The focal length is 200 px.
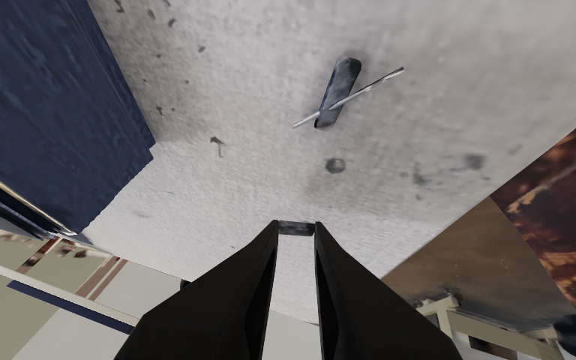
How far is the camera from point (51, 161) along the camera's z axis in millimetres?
71

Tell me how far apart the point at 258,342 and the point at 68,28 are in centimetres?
13.6

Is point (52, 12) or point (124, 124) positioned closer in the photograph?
point (52, 12)

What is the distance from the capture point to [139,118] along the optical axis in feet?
0.367

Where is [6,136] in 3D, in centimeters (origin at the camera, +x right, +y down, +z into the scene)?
(-8.6, -1.3, 6.0)

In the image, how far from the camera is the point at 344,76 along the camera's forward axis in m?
0.067

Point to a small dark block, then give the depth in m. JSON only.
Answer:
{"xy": [285, 228], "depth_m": 0.112}

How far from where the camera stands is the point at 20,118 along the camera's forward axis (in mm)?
63

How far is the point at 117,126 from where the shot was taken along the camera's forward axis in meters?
0.092

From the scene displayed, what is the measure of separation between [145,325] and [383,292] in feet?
0.183

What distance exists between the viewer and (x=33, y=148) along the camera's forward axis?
67 mm

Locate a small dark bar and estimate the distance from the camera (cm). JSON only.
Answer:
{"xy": [346, 64], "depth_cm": 6.5}

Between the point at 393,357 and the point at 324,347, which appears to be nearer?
the point at 393,357

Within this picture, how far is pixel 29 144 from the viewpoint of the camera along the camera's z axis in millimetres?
66

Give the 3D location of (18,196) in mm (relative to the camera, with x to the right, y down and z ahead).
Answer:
(-88, 5, 65)

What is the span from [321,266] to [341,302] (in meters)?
0.048

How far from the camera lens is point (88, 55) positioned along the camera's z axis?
7.7 centimetres

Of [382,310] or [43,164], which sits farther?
[43,164]

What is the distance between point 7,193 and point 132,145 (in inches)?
1.71
